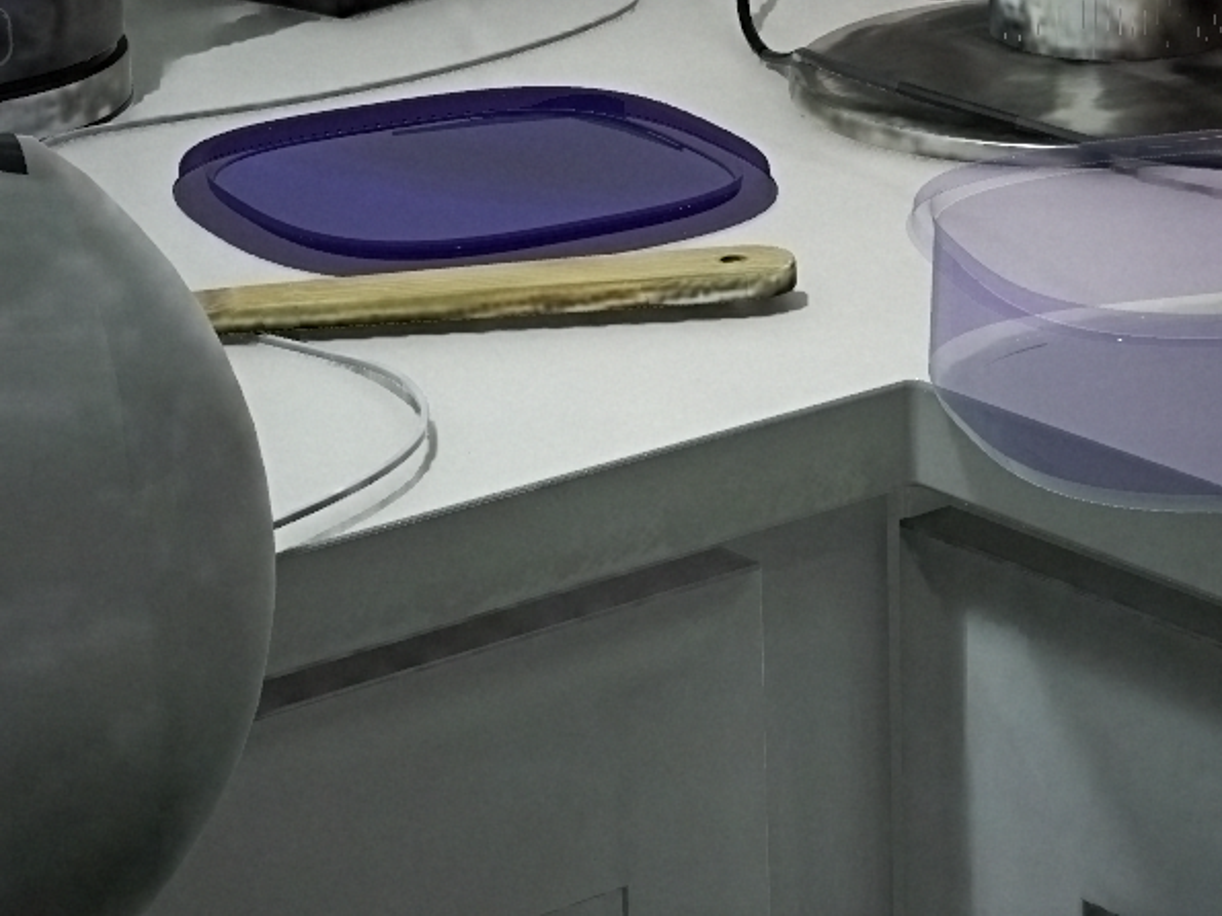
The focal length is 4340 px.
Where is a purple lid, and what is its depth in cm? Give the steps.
Position in the image: (479, 185)
Edge pixels: (176, 203), (761, 153)
Size in pixels = √((761 - 176)² + (203 - 153)²) = 587 px
True size ≈ 18.0 cm
Depth = focal length · true size / size in pixels = 4340 · 18.0 / 587 = 133.1 cm
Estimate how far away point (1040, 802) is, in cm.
118.2
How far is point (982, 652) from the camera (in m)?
1.187
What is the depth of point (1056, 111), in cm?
137.3
